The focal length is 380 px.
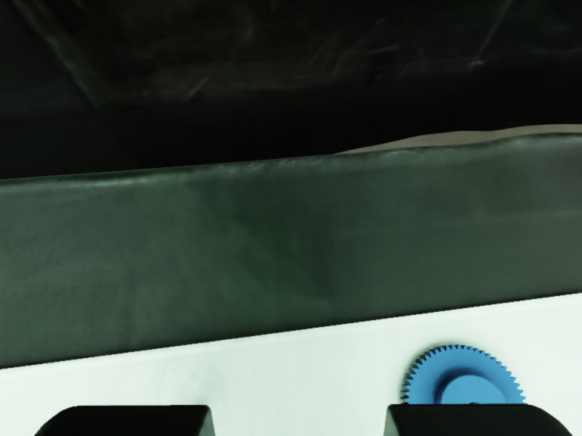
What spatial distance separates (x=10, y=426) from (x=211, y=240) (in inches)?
5.69

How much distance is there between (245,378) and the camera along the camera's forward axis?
21.1cm

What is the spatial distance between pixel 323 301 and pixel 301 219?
0.053 metres

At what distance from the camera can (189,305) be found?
9.11 inches

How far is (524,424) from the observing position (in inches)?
1.69

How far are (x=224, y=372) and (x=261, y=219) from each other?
9.3 centimetres

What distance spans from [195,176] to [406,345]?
169 millimetres

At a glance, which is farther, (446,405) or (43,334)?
(43,334)

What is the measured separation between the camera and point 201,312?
23.0cm

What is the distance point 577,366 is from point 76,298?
0.290 m

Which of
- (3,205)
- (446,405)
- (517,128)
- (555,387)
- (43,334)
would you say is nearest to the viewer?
(446,405)

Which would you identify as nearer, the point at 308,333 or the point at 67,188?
the point at 308,333

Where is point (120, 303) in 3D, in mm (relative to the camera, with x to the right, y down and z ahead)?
(-103, 52, 233)

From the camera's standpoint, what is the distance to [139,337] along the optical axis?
226 mm

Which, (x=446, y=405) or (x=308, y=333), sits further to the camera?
(x=308, y=333)

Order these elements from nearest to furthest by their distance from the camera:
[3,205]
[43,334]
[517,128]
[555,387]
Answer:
[555,387] → [43,334] → [3,205] → [517,128]

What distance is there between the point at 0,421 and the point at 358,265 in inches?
8.52

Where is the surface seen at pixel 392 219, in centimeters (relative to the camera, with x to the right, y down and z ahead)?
(6.5, 0.1, 24.5)

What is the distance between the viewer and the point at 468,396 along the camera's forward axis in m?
0.186

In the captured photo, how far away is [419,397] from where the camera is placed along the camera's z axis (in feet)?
0.643

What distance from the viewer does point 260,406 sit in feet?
0.674

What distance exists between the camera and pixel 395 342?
215 millimetres

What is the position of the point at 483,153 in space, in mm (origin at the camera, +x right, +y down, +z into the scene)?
(131, -44, 260)
